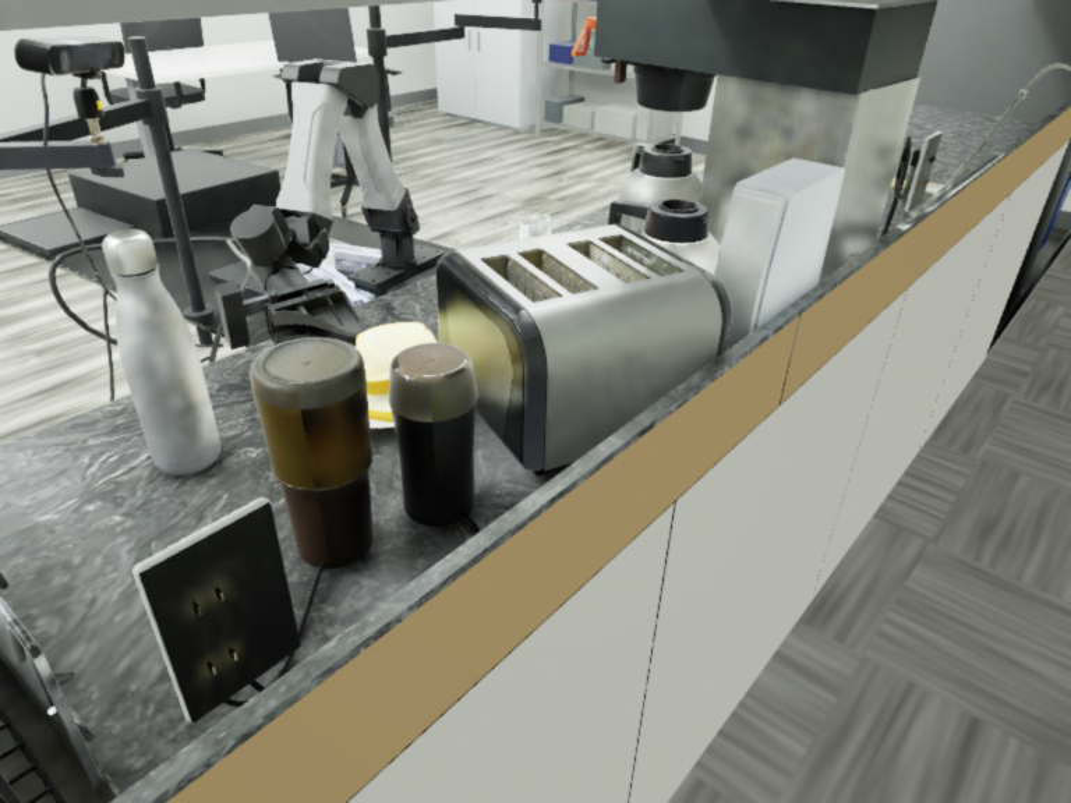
sensor-to-grey bottle at (151, 378) distance = 74.6 cm.
the lidded cylinder at (444, 455) major axis length = 18.4 cm.
the lidded cylinder at (444, 455) measured width = 7.4 cm.
depth to the lidded cylinder at (444, 455) = 71.0 cm.
camera range to the brown container at (301, 441) = 61.4 cm.
